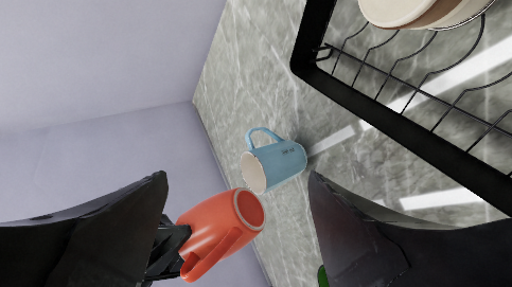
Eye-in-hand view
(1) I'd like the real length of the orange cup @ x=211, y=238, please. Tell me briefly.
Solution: Estimated 122 millimeters.
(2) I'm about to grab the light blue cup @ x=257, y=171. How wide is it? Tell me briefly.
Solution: 116 millimeters
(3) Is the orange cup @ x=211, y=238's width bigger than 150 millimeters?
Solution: No
